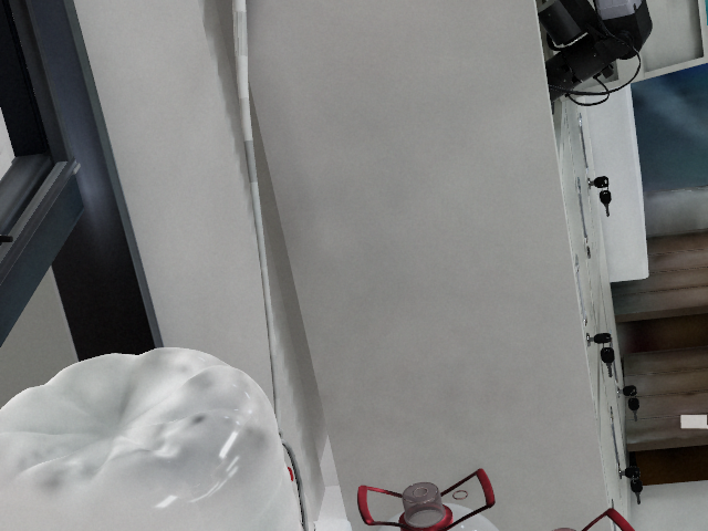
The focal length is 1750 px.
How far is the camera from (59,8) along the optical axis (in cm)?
247.3

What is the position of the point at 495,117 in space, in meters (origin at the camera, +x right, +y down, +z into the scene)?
(0.202, -0.211, 2.511)

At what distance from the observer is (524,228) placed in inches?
101.70

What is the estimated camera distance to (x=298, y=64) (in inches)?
98.88

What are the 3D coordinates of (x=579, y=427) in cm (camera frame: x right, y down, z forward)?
(35.0, 25.2, 272.5)

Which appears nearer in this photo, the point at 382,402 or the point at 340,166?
the point at 340,166

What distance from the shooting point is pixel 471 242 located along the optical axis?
2605 mm

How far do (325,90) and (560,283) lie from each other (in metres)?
0.456

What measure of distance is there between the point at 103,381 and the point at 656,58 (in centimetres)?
160.1

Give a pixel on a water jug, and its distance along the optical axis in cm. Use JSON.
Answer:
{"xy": [427, 506], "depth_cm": 263.8}

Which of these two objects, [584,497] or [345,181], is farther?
[584,497]

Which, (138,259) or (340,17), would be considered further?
(138,259)

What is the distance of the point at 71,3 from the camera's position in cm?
249.8

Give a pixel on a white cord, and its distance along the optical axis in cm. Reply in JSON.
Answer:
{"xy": [243, 112], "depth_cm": 244.8}

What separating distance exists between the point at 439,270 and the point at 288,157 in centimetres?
28.5

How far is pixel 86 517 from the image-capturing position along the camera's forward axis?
1.281 metres

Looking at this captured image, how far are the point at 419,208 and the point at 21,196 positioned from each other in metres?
0.582

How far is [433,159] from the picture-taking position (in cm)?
255.2

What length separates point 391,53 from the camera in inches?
97.90
